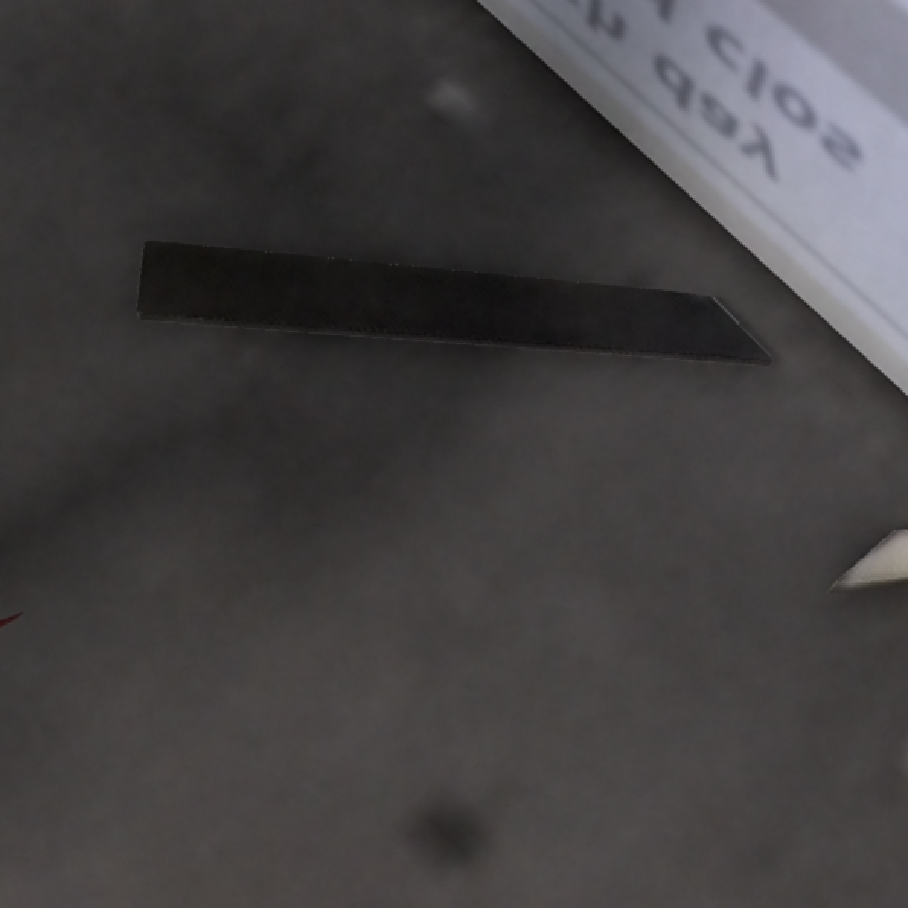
How far is the small dark strip at x=556, y=306 from where the picture was taken?
A. 35.0 centimeters B. 55.1 centimeters C. 22.2 centimeters
Answer:
C
How long is the small dark strip at x=556, y=306?
A. 10.0 centimeters B. 44.4 centimeters C. 21.1 centimeters D. 93.5 centimeters
Answer:
A
